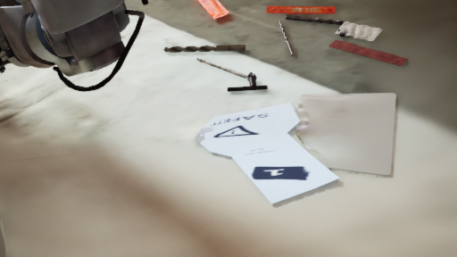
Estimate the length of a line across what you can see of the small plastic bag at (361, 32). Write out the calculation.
Physical size: about 5.9 cm
Opposite edges: (339, 28), (377, 35)
Size in the image = sqrt((377 - 339)^2 + (35 - 28)^2) = 39 px
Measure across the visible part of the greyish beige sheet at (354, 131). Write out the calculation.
Physical size: about 12.4 cm
Opposite edges: (296, 128), (393, 134)
Size in the image = sqrt((393 - 296)^2 + (134 - 128)^2) = 97 px
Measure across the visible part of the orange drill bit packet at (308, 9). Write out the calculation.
Physical size: about 10.5 cm
Opposite edges: (267, 9), (334, 9)
Size in the image = 334 - 267 = 67 px
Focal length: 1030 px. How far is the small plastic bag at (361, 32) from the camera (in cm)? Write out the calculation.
Distance = focal length * physical size / size in the image = 1030 * 5.9 / 39 = 155.8 cm
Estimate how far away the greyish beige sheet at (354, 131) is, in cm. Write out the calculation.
Distance = focal length * physical size / size in the image = 1030 * 12.4 / 97 = 131.7 cm
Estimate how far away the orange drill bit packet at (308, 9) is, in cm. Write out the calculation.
Distance = focal length * physical size / size in the image = 1030 * 10.5 / 67 = 161.4 cm
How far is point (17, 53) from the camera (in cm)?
127.6
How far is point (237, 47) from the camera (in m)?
1.51
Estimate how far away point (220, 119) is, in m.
1.36
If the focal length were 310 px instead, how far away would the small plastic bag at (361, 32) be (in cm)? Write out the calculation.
Distance = focal length * physical size / size in the image = 310 * 5.9 / 39 = 46.9 cm
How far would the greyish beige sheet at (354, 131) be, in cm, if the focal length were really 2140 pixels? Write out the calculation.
Distance = focal length * physical size / size in the image = 2140 * 12.4 / 97 = 273.6 cm
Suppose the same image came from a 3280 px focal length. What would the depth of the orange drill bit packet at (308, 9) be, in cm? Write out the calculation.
Distance = focal length * physical size / size in the image = 3280 * 10.5 / 67 = 514.0 cm
